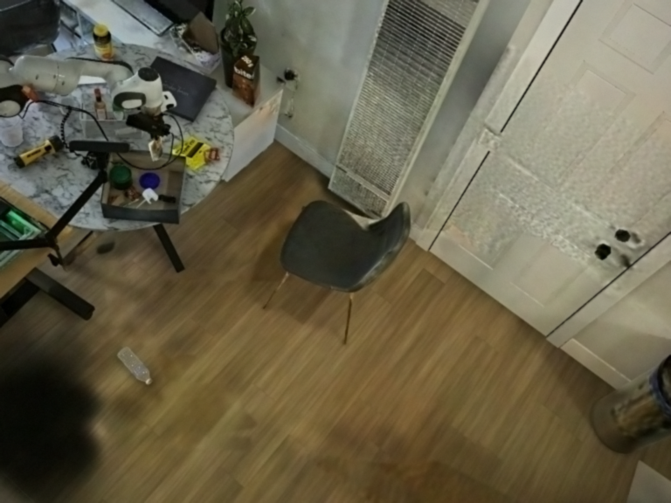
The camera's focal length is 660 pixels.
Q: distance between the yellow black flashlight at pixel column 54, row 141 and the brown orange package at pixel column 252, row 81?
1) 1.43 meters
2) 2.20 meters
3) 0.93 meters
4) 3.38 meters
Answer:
3
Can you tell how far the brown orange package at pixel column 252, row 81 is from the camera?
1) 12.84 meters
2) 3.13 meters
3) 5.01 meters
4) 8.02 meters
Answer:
2
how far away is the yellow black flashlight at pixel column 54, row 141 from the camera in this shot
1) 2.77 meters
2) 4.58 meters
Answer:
1
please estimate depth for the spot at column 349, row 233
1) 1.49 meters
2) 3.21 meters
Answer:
2
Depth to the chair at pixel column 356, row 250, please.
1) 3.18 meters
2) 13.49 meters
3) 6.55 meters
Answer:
1
